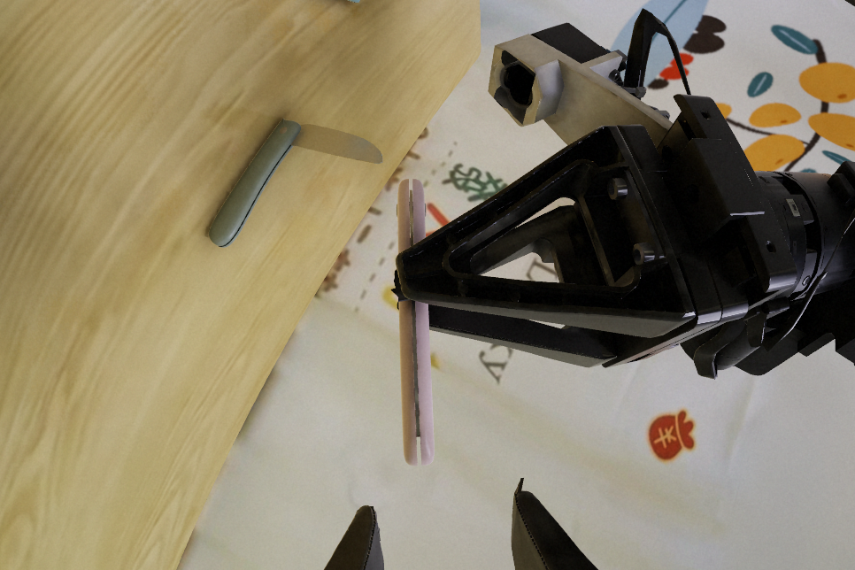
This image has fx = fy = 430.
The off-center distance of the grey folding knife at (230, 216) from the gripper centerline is 11.7 centimetres left.
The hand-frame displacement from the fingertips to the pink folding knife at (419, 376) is 0.5 centimetres left, 2.0 centimetres up and 3.2 centimetres forward.
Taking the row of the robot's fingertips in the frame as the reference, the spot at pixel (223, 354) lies above it.
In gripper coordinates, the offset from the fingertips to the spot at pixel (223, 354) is 15.5 centimetres left, 6.5 centimetres down and 18.9 centimetres forward.
